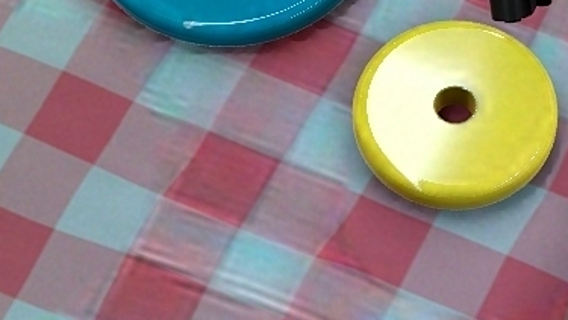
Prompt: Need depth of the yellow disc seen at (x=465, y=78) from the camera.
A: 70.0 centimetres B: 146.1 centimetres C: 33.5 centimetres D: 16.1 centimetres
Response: A: 70.0 centimetres

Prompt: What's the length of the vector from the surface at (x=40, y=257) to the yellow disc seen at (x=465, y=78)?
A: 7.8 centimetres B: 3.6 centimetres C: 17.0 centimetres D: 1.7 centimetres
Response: C: 17.0 centimetres

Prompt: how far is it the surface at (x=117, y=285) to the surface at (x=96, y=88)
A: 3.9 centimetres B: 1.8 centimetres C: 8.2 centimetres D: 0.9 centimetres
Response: C: 8.2 centimetres

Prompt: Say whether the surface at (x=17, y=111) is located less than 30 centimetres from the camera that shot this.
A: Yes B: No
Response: B: No

